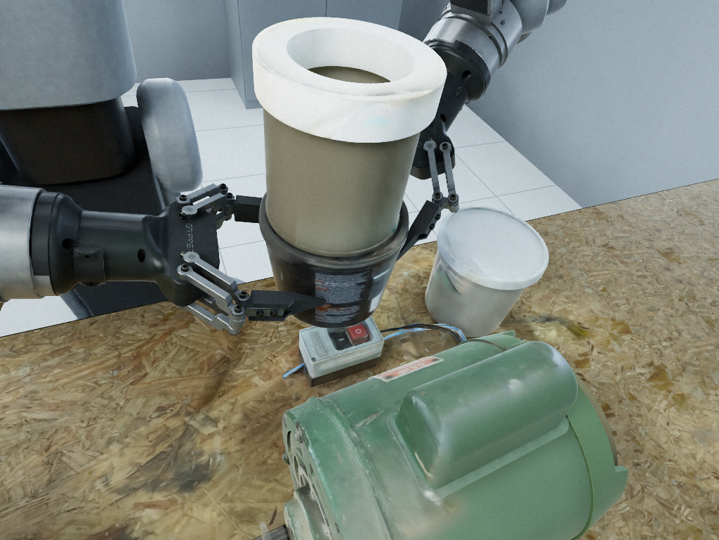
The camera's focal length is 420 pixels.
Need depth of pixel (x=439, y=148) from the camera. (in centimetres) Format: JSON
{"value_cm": 36.8}
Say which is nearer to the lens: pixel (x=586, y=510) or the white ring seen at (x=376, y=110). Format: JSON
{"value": "white ring seen at (x=376, y=110)"}
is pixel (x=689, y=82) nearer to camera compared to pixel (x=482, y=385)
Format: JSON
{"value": false}
